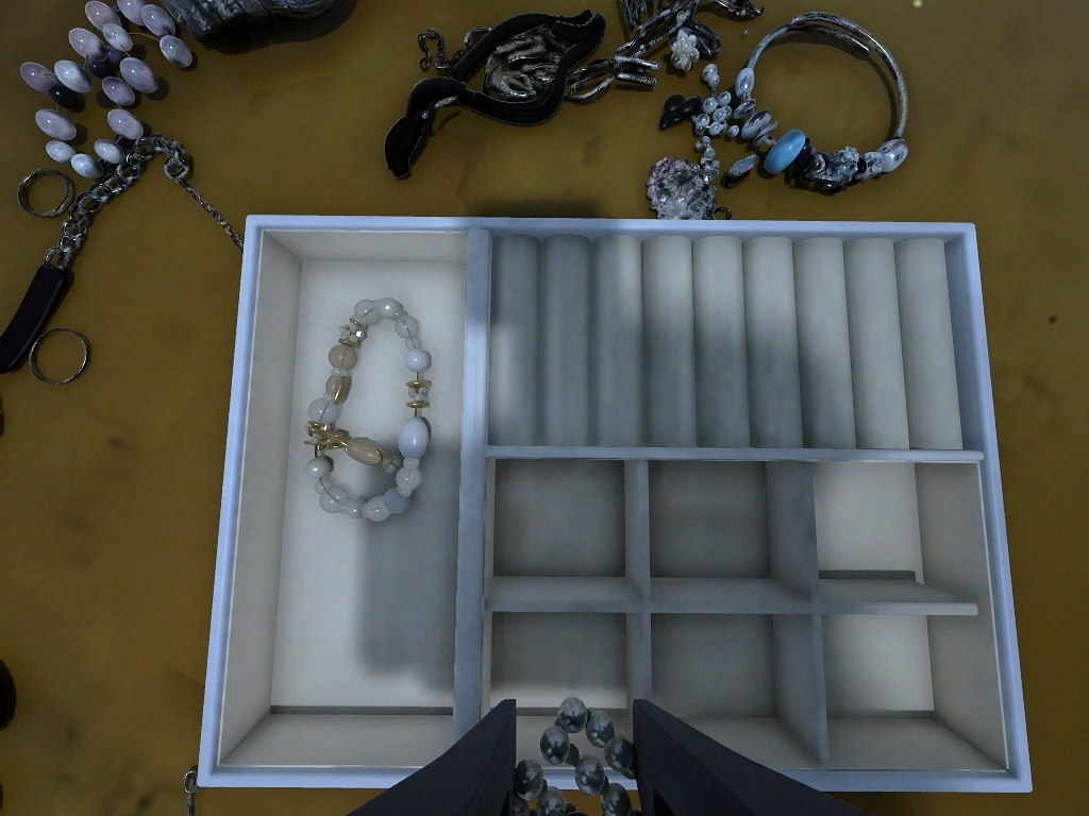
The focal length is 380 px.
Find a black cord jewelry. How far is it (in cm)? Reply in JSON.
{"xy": [523, 95], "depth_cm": 13.7}
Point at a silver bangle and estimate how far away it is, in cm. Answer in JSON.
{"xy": [824, 167], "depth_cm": 12.8}
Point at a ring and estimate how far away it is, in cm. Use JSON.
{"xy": [68, 197], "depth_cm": 13.7}
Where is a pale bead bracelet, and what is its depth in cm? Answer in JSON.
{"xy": [339, 502], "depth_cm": 11.9}
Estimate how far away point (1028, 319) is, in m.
0.136
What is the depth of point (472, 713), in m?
0.100
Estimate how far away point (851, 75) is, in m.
0.145
